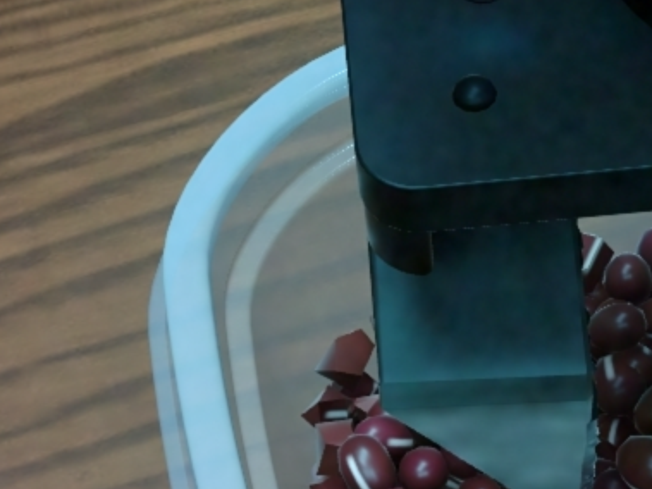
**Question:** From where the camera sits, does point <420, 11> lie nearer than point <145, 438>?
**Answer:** Yes.

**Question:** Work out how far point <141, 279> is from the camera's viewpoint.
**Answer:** 49.4cm.

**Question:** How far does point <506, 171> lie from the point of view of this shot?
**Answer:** 28.7cm.

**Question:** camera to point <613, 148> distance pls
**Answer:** 28.8cm.

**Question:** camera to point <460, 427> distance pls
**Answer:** 32.1cm.

